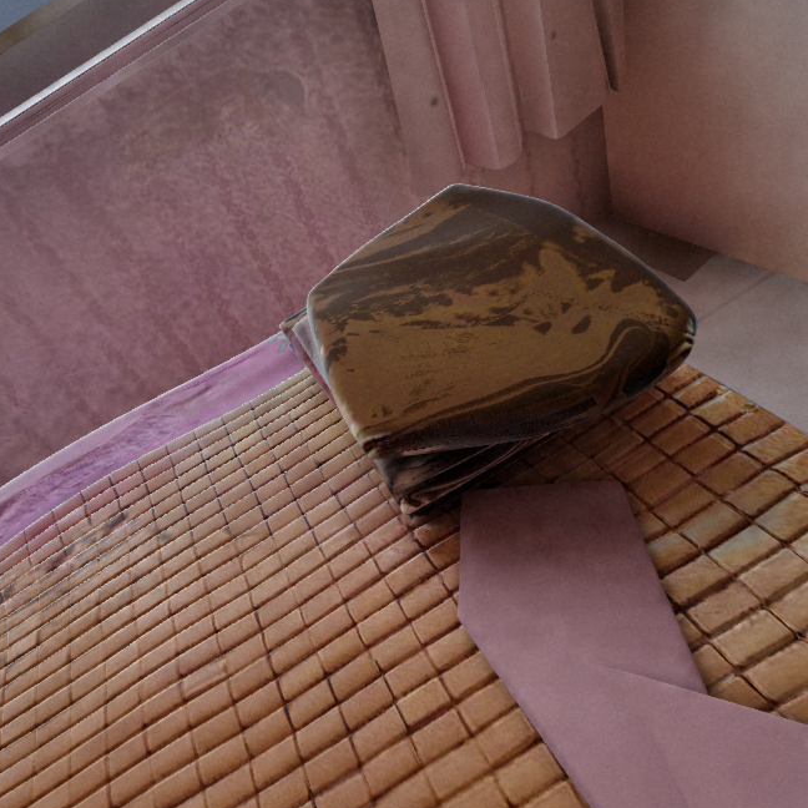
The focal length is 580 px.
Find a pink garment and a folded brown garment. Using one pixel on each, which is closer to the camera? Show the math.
Pink garment: pixel (721, 773), depth ≈ 28.0 cm
Folded brown garment: pixel (476, 317), depth ≈ 42.4 cm
Compare the depths: 28.0 < 42.4
Closer: pink garment
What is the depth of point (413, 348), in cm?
43.5
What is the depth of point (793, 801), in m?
0.263
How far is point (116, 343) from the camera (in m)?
1.265
